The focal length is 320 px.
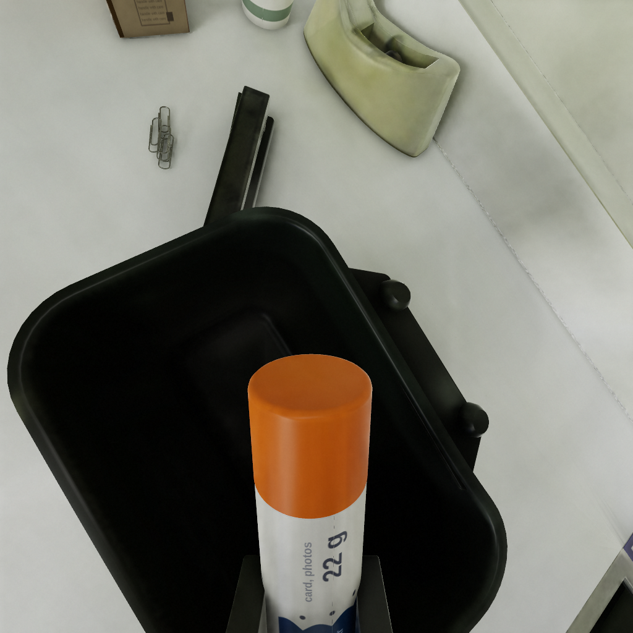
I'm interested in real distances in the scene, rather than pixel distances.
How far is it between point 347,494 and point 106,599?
28.6 cm

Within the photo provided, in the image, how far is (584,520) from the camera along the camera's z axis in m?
0.34

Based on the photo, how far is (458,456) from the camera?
13.3 cm

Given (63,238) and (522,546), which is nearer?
(63,238)

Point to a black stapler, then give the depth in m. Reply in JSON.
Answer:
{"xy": [240, 153], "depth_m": 0.257}

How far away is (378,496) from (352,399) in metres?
0.19

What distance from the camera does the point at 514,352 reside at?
1.141 feet

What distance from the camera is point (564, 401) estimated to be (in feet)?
1.16

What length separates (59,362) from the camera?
0.388 ft

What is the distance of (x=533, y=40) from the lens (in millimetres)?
273

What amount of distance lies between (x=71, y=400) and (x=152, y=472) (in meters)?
0.05

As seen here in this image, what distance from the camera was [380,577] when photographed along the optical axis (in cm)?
8.2

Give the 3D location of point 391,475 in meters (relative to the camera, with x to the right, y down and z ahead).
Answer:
(0.050, 0.105, 0.209)

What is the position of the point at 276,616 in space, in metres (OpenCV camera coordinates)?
(-0.010, 0.072, 0.076)

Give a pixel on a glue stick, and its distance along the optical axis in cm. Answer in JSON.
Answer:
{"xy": [302, 570], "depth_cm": 6.8}

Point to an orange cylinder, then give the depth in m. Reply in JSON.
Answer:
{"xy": [297, 458], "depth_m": 0.059}

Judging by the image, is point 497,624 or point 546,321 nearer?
point 497,624

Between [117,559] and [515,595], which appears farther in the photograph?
[515,595]

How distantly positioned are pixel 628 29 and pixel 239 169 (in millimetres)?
301

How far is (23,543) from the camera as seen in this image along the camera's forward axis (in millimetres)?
224

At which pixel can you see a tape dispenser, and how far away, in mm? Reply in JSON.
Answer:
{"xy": [361, 70], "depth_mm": 313}
